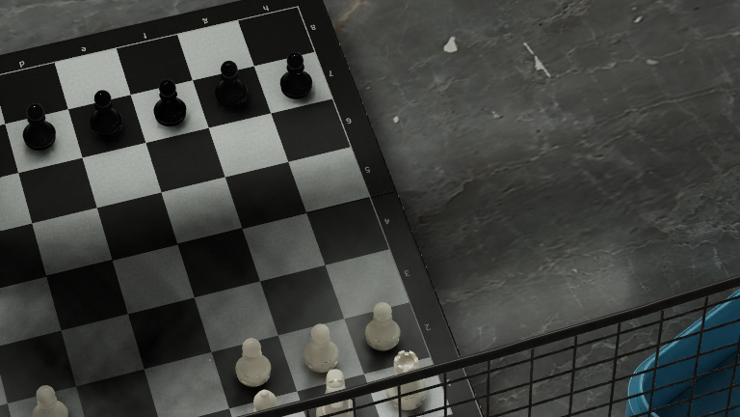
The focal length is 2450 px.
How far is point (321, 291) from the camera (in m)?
1.140
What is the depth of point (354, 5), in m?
1.272
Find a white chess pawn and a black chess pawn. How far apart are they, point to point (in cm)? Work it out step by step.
White chess pawn: at (321, 350), depth ≈ 110.6 cm
Black chess pawn: at (105, 114), depth ≈ 119.0 cm
Gap across the image ≈ 15.3 cm
Depth gap = 119.0 - 110.6 = 8.4 cm
Total distance = √(gap across the image² + depth gap²) = √(15.3² + 8.4²) = 17.5 cm
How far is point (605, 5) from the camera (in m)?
1.270
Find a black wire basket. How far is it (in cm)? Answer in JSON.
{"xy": [450, 366], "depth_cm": 66.9}
